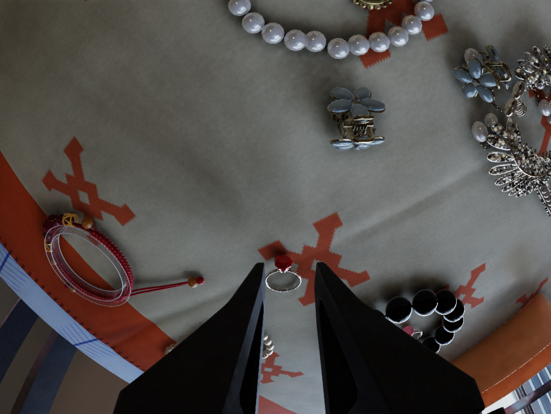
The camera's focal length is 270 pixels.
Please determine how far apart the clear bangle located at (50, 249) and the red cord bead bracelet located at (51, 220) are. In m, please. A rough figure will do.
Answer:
0.02 m.
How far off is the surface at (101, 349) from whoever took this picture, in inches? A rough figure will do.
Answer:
8 in.
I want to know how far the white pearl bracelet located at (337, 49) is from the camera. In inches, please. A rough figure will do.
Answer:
3 in.
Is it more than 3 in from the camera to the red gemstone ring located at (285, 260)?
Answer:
Yes.
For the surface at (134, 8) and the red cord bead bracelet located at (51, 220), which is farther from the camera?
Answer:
The red cord bead bracelet located at (51, 220).
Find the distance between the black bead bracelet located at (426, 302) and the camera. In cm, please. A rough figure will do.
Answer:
13 cm.
